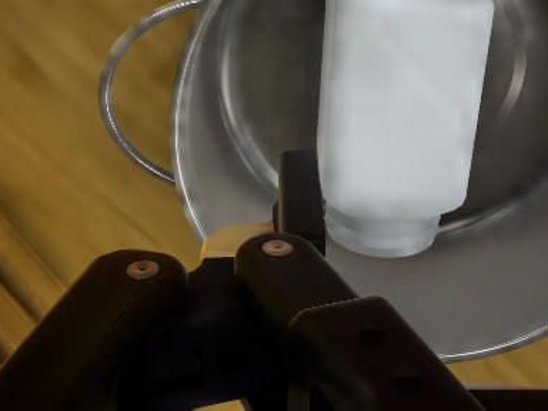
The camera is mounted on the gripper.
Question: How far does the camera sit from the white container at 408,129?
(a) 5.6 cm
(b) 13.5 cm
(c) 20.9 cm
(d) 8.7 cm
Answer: c

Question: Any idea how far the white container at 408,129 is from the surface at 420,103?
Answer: 0.7 cm

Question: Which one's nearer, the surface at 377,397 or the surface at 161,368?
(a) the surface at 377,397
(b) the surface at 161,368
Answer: a

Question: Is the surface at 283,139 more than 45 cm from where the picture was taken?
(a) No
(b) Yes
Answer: a

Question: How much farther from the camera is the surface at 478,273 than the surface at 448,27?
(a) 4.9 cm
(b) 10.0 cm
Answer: a

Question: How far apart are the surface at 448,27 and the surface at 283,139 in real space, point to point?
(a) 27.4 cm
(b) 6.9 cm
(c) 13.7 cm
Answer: b

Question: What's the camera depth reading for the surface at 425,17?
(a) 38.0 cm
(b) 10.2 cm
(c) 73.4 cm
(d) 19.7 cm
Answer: d

